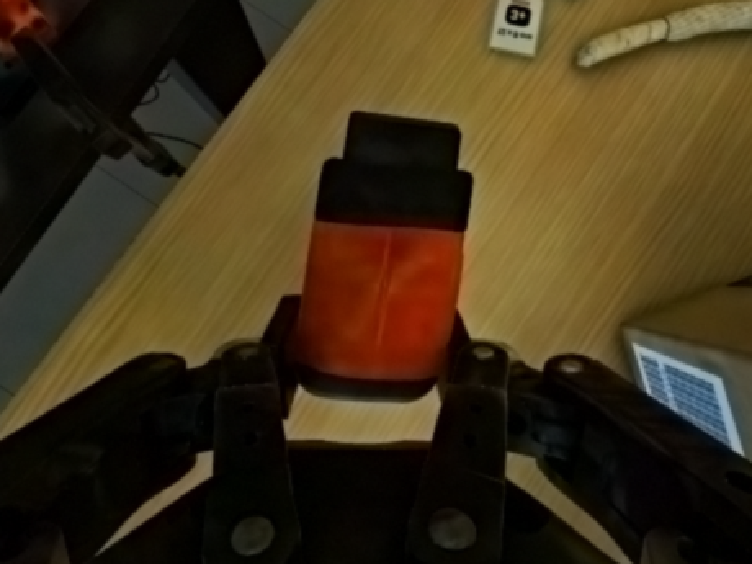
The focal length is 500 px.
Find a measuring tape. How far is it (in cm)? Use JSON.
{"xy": [380, 331], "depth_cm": 12.2}
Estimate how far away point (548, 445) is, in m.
0.110
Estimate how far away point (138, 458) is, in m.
0.101
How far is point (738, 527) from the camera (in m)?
0.071
